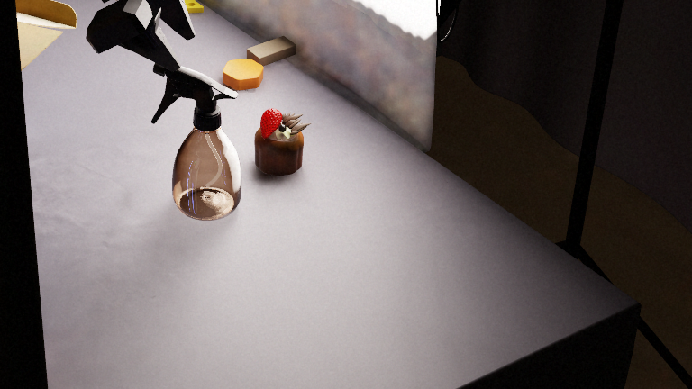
Judging from the image, how far is the orange block near [240, 79] from the spot at pixel [177, 243]? Round it. Use a full sentence.
The distance from the orange block near [240, 79] to the spot at pixel [177, 243] is 0.3 meters.

Would you say the brown chocolate cake near [278, 146] lies more than 0.8 meters from where the camera is? (yes/no)
yes

From the camera, how far is the orange block near [240, 79]? Round it. Use a full sentence.
Seen from the camera, the orange block near [240, 79] lies at a depth of 1.9 meters.

Is the plain block near [276, 47] more distant from the camera than 0.9 meters? (yes/no)
yes

